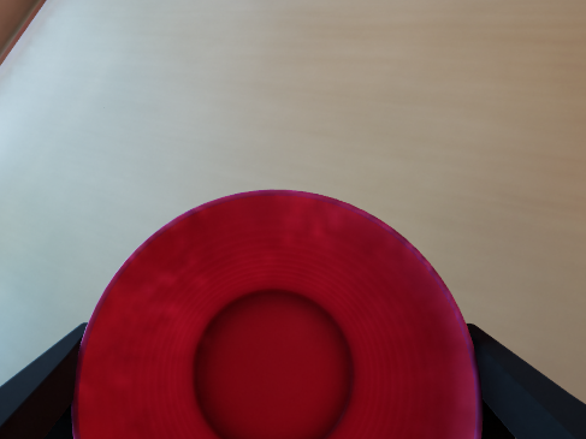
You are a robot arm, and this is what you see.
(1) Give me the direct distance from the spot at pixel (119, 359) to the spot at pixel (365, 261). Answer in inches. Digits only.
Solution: 2.3
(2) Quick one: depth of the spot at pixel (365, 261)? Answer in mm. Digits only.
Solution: 136
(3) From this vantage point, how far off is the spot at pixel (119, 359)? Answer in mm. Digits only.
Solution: 125
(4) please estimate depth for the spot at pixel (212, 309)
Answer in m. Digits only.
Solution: 0.182
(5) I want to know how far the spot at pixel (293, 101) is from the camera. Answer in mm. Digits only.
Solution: 440
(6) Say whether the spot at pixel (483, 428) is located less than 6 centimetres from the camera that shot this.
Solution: No.
